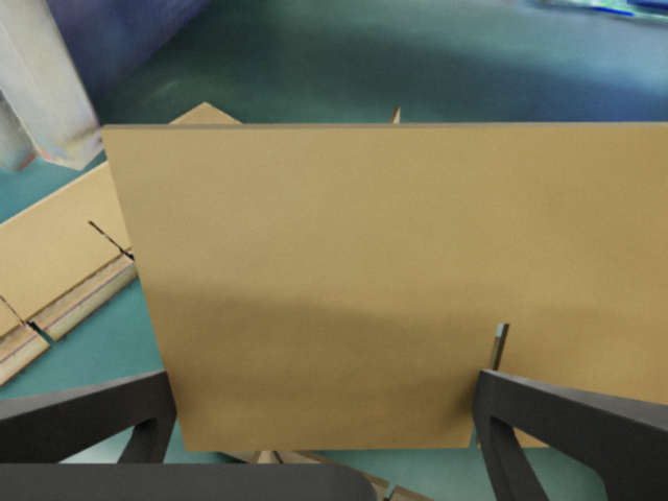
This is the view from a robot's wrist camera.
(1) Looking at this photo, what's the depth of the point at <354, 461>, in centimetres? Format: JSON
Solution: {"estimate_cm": 30.9}
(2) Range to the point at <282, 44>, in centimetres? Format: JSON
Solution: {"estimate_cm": 61.7}
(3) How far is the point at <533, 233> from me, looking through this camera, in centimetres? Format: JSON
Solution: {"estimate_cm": 10.5}
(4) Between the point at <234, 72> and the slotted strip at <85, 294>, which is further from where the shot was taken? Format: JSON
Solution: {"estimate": "point at <234, 72>"}
